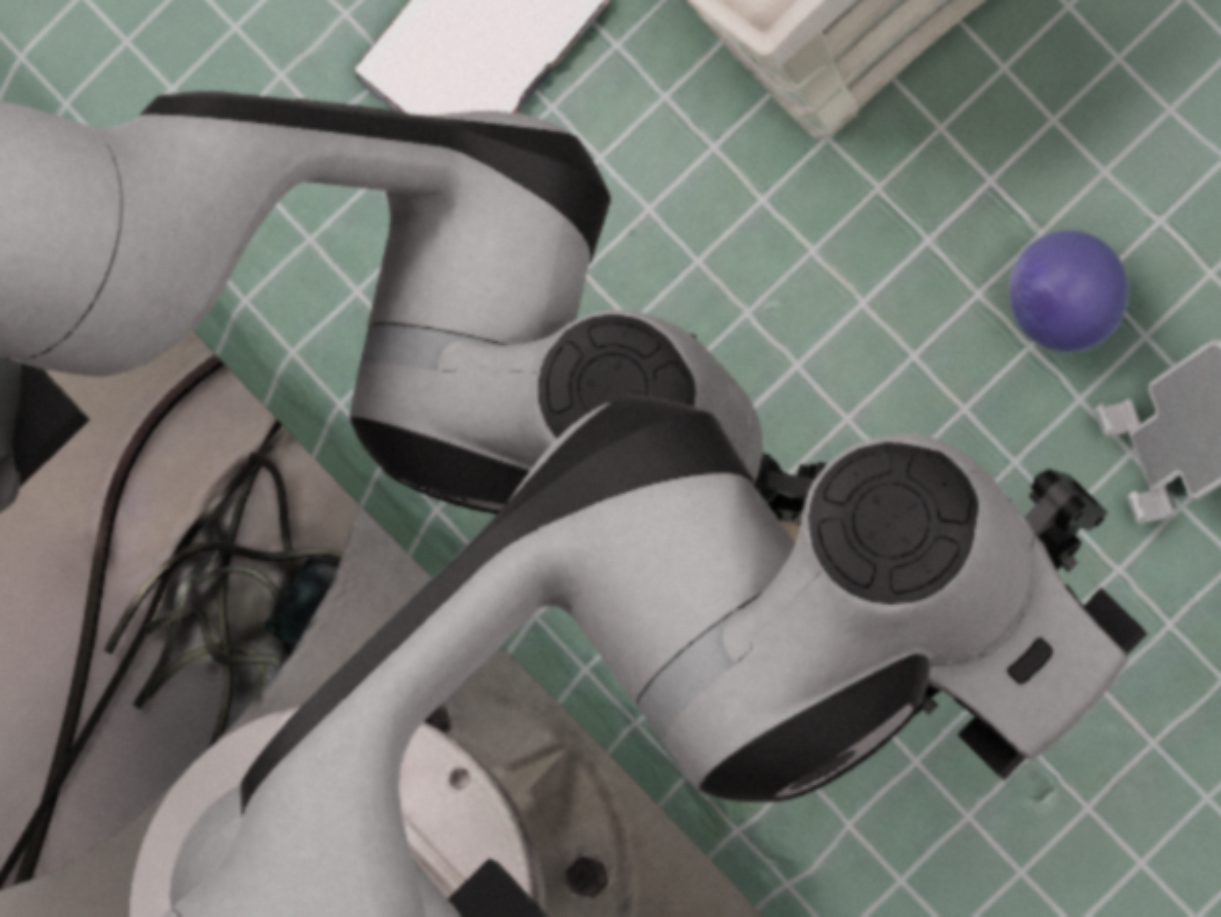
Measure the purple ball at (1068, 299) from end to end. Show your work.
Actual size ≈ 6.4 cm
Opposite edges: (1068, 230), (1068, 353)
Size in the image = 353 − 230 = 123 px
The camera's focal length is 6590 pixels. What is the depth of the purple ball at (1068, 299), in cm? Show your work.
Depth = focal length × actual size ÷ size in the image = 6590 × 6.4 ÷ 123 = 342.9 cm
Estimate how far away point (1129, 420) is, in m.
3.442
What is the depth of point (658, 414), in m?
2.804
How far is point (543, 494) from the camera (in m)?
2.793
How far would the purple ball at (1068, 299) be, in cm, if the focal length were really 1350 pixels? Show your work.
Depth = focal length × actual size ÷ size in the image = 1350 × 6.4 ÷ 123 = 70.2 cm
